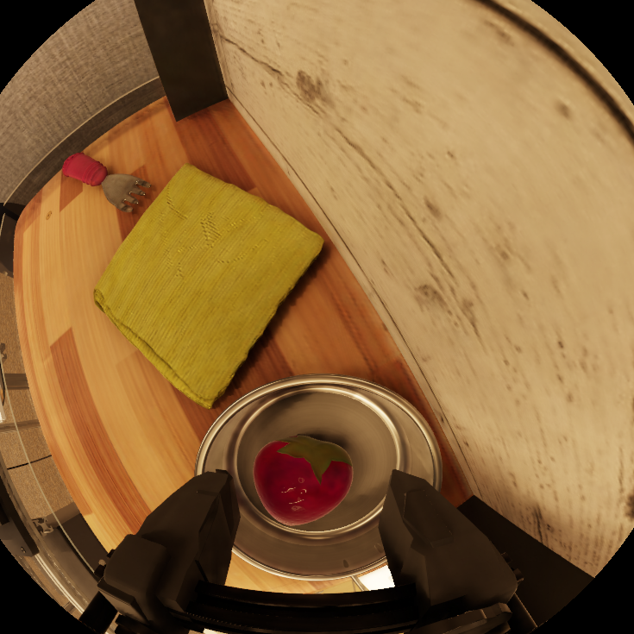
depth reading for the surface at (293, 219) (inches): 4.8
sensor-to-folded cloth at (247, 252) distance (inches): 4.7
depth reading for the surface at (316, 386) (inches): 4.6
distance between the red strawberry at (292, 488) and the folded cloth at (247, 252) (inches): 4.0
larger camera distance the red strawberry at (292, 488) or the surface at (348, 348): surface at (348, 348)
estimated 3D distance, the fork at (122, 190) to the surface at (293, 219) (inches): 5.0
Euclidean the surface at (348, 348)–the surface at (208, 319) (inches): 2.6
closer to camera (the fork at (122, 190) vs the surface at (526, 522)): surface at (526, 522)
